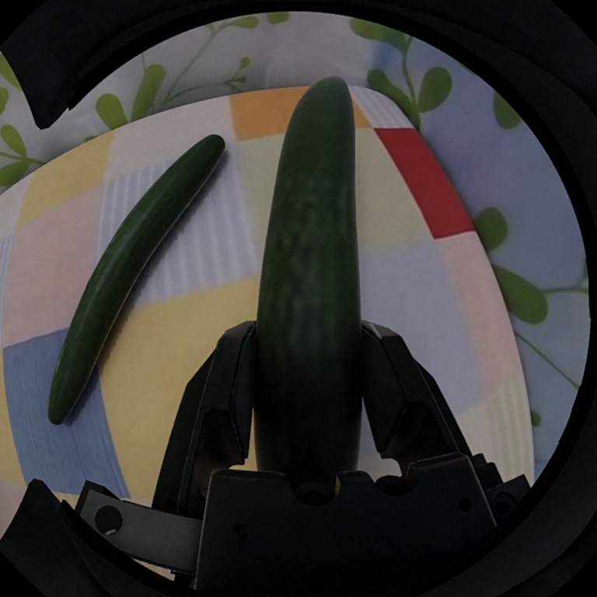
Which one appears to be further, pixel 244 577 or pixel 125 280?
pixel 125 280

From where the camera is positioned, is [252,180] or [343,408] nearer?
[343,408]

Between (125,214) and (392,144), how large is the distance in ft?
0.874

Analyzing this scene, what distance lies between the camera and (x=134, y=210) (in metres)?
0.160

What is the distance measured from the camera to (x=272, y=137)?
0.226 metres

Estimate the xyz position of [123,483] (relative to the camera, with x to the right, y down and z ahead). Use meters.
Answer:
(-0.130, 0.137, 0.136)

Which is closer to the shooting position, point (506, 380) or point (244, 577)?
point (244, 577)

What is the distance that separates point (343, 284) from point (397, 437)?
1.97 inches

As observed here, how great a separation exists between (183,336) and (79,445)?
5.26 inches

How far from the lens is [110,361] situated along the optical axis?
0.162 m

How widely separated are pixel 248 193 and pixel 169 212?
6.7cm

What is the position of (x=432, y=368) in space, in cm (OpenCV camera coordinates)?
(9.8, 5.1, 17.5)

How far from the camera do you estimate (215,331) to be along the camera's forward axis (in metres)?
0.174

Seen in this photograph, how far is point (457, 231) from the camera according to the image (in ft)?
0.690

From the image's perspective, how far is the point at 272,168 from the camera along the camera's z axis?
0.215 meters

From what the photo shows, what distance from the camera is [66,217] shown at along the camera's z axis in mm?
192

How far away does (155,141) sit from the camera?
22.1 centimetres

